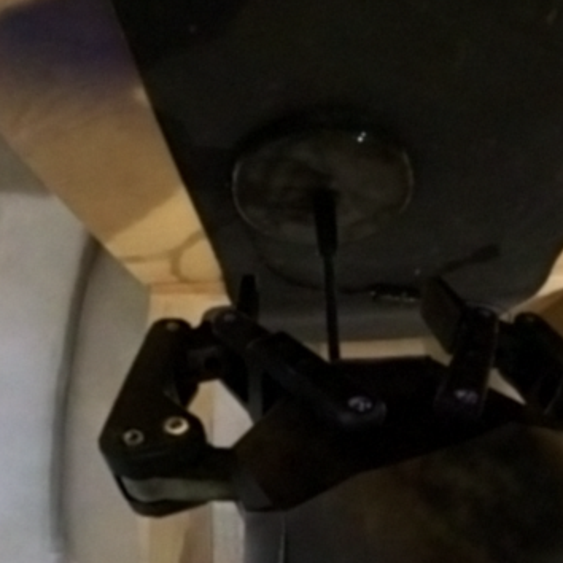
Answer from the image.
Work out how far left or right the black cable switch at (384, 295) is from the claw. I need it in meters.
right by 0.083
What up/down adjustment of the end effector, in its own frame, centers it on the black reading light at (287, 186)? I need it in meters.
up by 0.037
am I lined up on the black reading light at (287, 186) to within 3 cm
no
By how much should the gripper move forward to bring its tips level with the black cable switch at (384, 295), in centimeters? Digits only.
17.4
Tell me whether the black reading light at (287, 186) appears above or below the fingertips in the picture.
above
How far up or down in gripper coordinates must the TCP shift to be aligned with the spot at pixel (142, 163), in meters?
up by 0.055
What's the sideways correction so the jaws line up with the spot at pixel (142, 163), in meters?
left by 0.127
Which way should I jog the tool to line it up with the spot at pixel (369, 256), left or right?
right
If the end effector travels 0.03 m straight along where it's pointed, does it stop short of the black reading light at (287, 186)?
yes
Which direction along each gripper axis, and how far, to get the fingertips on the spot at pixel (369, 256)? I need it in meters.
right by 0.062 / down by 0.047 / forward by 0.171
